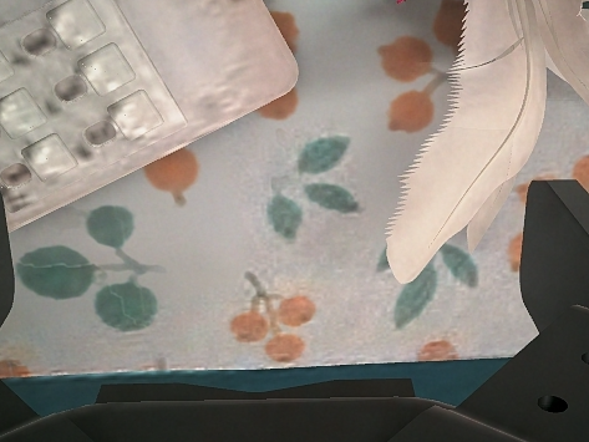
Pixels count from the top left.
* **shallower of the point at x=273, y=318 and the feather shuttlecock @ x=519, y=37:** feather shuttlecock @ x=519, y=37
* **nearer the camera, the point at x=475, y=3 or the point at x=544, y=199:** point at x=544, y=199
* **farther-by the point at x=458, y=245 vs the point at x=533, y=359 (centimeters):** 37.8
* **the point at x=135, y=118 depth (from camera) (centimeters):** 40.5
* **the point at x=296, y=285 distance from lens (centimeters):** 46.5
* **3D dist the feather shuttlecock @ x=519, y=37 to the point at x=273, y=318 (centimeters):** 19.8
